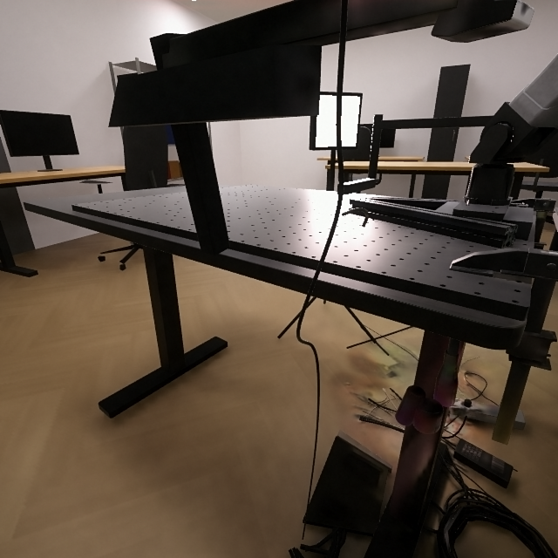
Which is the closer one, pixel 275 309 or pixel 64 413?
pixel 64 413

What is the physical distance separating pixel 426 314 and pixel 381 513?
829 millimetres

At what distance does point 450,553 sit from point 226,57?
1058mm

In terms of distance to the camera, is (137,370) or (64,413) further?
(137,370)

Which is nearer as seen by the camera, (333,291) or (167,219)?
(333,291)

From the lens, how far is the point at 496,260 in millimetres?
345

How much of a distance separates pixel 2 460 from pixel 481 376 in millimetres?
1783

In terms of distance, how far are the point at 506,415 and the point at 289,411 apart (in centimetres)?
90.5

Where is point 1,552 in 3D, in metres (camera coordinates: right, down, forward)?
(-0.683, 0.673, 0.798)

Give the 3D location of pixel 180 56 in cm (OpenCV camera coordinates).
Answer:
(-9.4, -21.3, 31.1)

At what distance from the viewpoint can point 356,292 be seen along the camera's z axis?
34.7 centimetres

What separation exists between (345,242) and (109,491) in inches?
39.44

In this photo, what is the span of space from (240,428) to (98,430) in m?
0.496

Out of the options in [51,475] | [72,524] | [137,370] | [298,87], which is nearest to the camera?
[298,87]

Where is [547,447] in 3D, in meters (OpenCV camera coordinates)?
(0.871, 0.546, 1.050)

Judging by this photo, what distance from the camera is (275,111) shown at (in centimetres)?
23.5

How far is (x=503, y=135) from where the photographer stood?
1.573 ft

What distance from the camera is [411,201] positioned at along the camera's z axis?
676 mm

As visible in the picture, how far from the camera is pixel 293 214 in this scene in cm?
67.9

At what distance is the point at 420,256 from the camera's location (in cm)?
41.1

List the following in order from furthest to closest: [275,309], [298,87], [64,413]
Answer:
[275,309], [64,413], [298,87]

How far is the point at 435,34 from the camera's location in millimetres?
195

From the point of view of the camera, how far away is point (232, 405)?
4.062 ft
